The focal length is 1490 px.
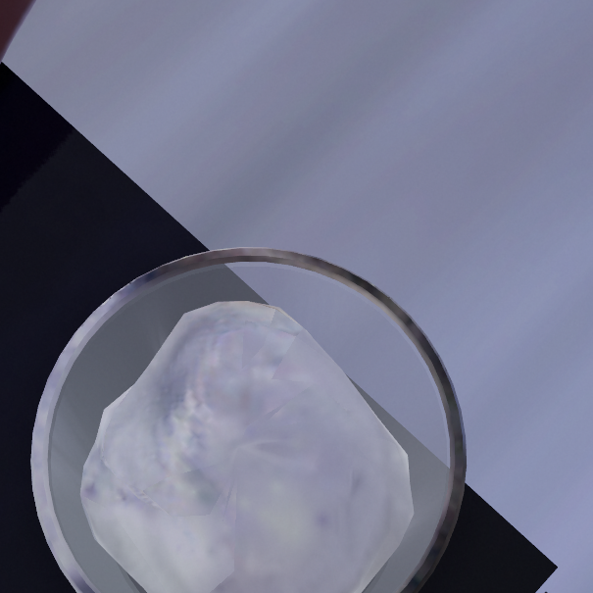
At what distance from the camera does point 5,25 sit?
0.342 meters

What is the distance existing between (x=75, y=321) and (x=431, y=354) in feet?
0.312

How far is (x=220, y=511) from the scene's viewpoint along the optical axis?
0.292 meters

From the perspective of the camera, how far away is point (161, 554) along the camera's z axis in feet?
0.967

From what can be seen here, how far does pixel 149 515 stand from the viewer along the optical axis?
11.72 inches

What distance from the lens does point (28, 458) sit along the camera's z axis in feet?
1.104

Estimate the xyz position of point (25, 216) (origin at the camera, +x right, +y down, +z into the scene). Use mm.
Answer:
(-65, -19, 356)

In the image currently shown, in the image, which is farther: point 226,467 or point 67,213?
point 67,213

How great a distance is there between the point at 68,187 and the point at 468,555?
0.128 metres

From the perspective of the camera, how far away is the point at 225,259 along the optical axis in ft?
0.985

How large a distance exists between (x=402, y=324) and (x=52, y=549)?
81mm

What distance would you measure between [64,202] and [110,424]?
0.074 m

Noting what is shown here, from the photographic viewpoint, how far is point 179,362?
0.305m

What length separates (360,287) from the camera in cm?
29.8

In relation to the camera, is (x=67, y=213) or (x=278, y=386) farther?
(x=67, y=213)

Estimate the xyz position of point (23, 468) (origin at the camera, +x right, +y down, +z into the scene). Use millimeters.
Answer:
(-62, 39, 336)

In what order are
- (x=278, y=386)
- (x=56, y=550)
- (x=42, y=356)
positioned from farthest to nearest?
(x=42, y=356), (x=278, y=386), (x=56, y=550)

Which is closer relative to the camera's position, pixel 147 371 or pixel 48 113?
pixel 147 371

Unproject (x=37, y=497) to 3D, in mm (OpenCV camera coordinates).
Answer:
(-49, 38, 283)

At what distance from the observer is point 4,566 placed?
32.8 centimetres

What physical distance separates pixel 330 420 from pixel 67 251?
90 mm

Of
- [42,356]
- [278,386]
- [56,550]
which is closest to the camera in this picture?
[56,550]

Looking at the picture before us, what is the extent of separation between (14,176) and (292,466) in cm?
11.2
